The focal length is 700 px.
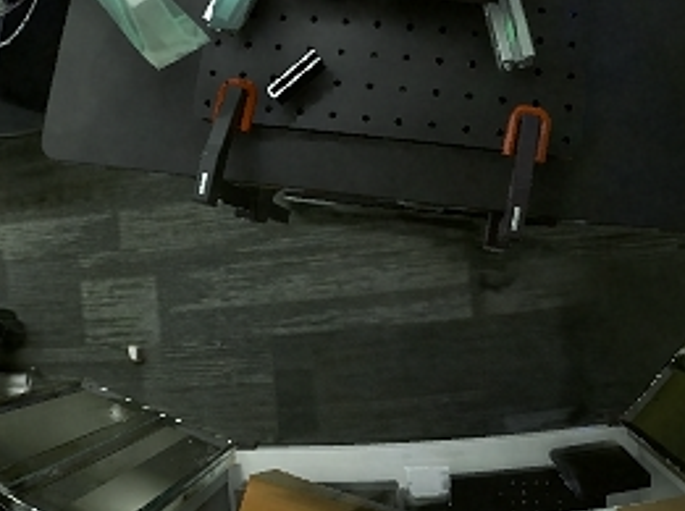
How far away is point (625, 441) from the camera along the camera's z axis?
1360mm

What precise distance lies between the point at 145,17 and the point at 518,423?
1.375m

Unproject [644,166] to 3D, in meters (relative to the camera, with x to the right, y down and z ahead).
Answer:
(0.233, -0.065, 0.498)

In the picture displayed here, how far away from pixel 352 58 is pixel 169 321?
4.277 ft

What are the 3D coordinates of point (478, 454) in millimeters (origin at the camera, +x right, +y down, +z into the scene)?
(283, 421, 1403)

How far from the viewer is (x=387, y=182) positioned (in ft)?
1.723

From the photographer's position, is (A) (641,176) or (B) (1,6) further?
(A) (641,176)

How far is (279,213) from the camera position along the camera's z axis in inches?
28.65

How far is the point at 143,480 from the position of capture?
3.804ft

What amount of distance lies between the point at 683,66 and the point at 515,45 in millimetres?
147

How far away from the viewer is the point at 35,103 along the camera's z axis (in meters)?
1.545

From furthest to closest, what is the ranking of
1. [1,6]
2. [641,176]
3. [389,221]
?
[389,221]
[641,176]
[1,6]

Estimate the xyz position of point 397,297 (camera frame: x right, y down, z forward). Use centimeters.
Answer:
(12.9, 9.9, 162.8)

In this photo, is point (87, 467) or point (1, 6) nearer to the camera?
point (1, 6)

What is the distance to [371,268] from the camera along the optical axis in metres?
1.639

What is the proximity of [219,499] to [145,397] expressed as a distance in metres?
0.414

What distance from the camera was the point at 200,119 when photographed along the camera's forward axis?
1.797 feet

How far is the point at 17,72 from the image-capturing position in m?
1.435

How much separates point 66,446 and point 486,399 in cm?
93.8

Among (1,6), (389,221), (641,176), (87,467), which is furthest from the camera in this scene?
(389,221)

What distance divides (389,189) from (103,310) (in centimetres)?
138.5

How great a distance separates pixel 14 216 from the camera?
5.833 ft

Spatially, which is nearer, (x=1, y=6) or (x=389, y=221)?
(x=1, y=6)
